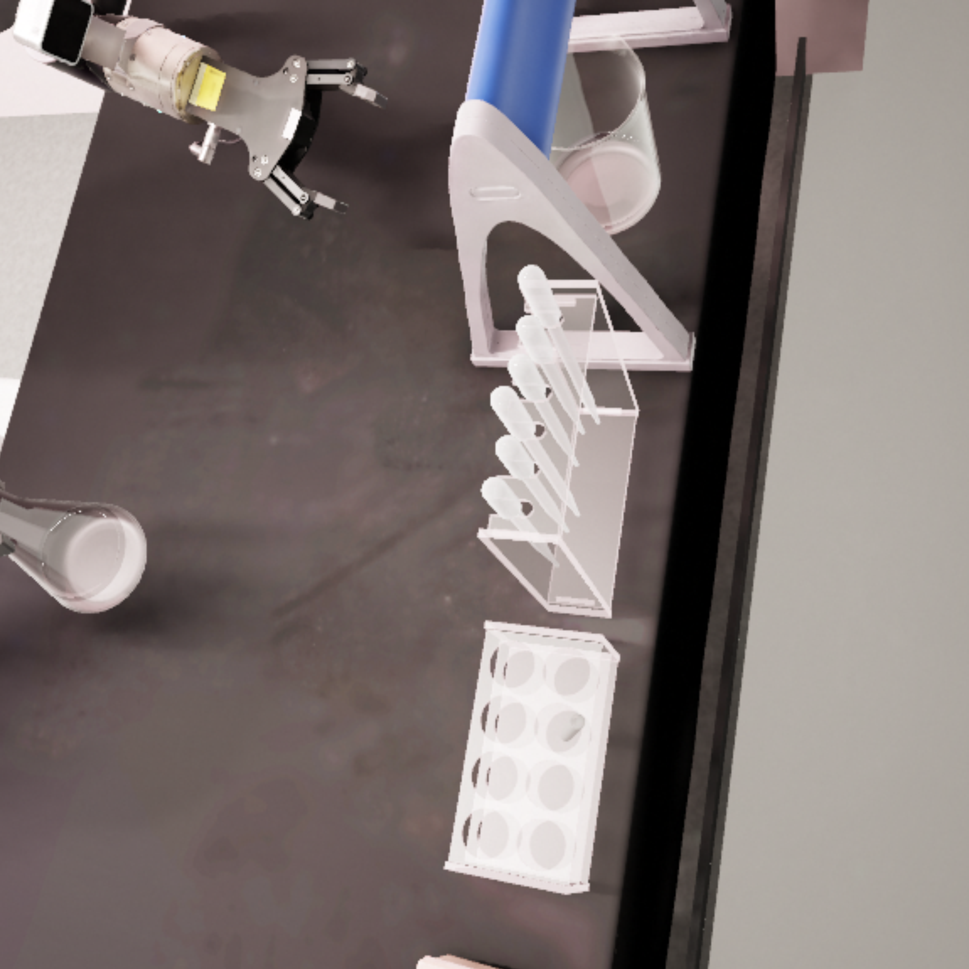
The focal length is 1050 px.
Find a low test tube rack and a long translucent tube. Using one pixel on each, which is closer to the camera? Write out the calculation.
Low test tube rack: at (551, 789), depth ~ 70.3 cm
Long translucent tube: at (545, 314), depth ~ 58.4 cm
Comparison: 58.4 < 70.3
Closer to the camera: long translucent tube
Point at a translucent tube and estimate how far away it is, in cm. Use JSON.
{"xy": [538, 344], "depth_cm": 57.2}
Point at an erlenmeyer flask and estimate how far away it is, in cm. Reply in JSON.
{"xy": [73, 546], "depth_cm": 73.7}
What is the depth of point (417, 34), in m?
0.925
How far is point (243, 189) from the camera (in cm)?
93.9
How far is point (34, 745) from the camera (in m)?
0.848
